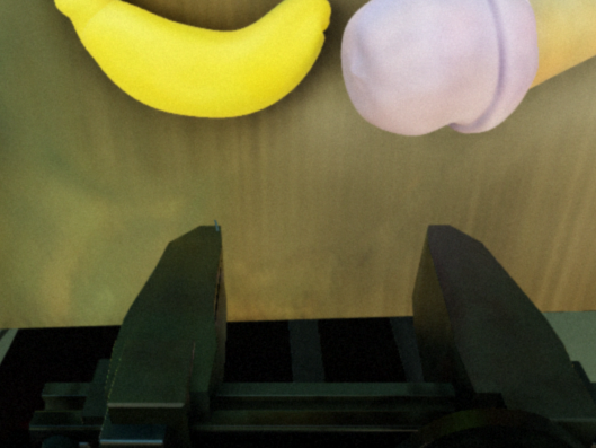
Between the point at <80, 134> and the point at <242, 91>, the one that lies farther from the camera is the point at <80, 134>.
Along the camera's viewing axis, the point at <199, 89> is 0.15 m out.
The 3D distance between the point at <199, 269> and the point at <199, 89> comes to 0.06 m.
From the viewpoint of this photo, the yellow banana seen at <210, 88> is 0.15 m away.
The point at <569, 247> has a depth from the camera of 0.21 m.
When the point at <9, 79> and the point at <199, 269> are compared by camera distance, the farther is the point at <9, 79>.
